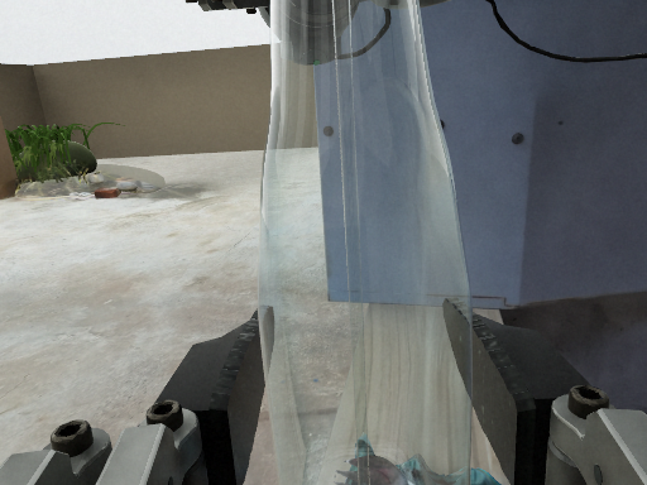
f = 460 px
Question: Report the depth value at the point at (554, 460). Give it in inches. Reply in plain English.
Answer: The point at (554, 460) sits about 2.8 in away.

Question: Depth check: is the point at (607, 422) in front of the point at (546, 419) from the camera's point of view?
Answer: yes

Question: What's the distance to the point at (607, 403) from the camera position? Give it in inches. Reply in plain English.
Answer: 2.6 in.

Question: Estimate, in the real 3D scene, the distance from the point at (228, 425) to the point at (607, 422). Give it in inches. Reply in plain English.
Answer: It's about 2.2 in.

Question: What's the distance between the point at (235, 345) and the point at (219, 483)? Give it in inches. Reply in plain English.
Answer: It's about 1.0 in.

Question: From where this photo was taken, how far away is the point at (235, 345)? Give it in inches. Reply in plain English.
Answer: 3.8 in or so.

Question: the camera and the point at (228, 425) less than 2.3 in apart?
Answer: no

